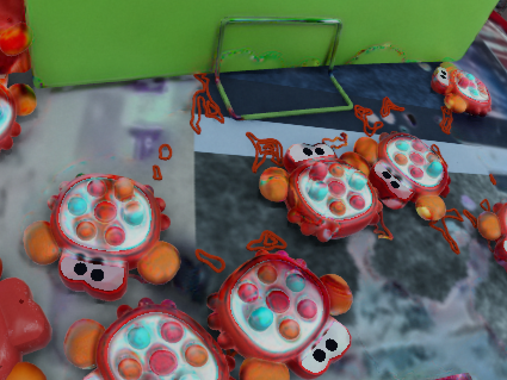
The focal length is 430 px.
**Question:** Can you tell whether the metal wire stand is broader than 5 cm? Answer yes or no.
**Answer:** Yes.

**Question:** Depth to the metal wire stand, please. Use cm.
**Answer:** 42.7 cm from the camera.

